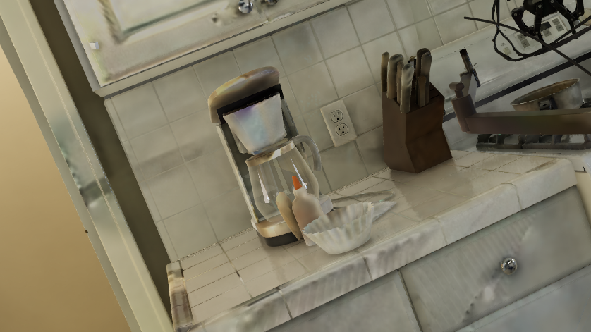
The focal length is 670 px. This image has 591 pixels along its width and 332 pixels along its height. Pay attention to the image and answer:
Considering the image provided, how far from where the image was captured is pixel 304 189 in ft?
4.43

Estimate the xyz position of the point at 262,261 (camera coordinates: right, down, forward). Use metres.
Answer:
(-0.068, 0.198, 1.391)

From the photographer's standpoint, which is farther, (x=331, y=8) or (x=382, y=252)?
(x=331, y=8)

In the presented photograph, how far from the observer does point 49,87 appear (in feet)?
5.36

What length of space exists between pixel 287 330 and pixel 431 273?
279mm

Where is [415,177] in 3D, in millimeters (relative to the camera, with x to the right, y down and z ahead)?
(283, 27, 1601)

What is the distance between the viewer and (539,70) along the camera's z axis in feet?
5.79

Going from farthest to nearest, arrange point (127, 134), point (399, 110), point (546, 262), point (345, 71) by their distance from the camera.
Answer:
1. point (345, 71)
2. point (127, 134)
3. point (399, 110)
4. point (546, 262)

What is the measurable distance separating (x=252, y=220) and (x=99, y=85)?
47.5cm

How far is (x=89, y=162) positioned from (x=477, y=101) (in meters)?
0.99

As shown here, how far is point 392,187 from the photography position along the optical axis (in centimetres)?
159.2

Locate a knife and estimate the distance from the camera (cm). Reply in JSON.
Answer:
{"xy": [405, 109], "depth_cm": 152.7}

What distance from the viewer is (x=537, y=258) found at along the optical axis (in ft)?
4.13

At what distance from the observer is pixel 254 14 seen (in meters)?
1.43

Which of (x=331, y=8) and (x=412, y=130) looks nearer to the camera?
(x=412, y=130)

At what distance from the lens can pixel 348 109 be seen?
180.5cm

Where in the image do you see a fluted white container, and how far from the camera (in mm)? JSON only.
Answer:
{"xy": [356, 223], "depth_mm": 1205}

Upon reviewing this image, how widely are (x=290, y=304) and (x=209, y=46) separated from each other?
596 mm

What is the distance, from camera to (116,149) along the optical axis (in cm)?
168.4
